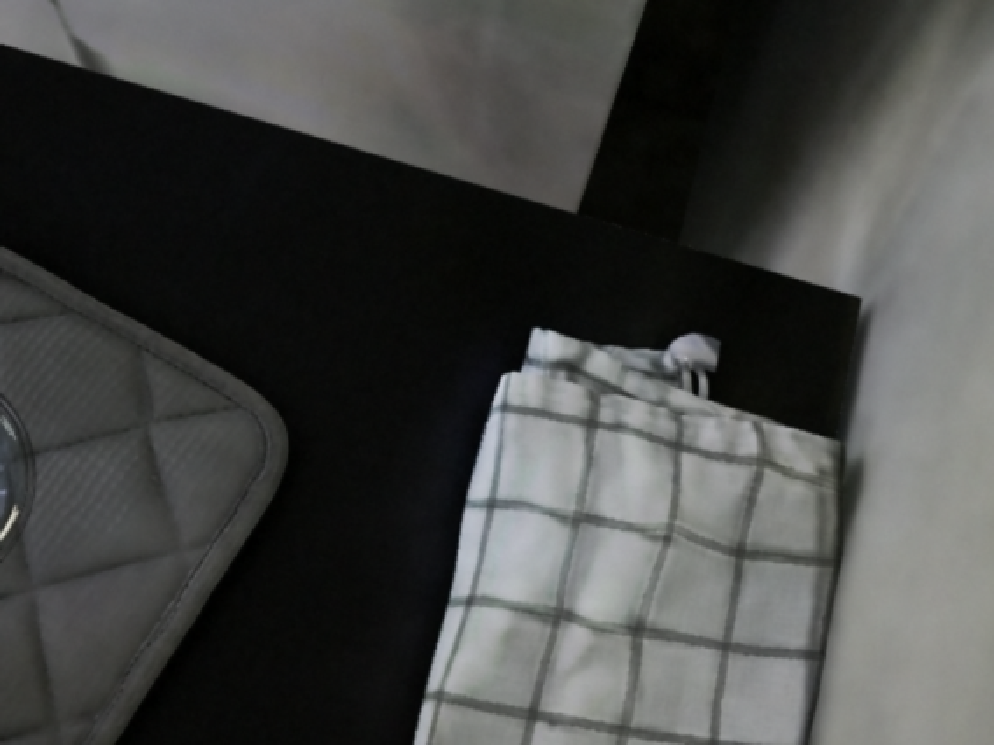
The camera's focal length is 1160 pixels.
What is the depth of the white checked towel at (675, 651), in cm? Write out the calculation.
Real size ≈ 14.9 cm
Endpoints: (447, 606), (820, 681)
Size in the image = sqrt((820 - 447)^2 + (681 - 606)^2) = 380 px
Distance from the camera = focal length * real size / size in the image = 1160 * 14.9 / 380 = 45.5 cm
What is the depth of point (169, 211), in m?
0.489
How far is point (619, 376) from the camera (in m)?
0.475
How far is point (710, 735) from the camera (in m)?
0.450
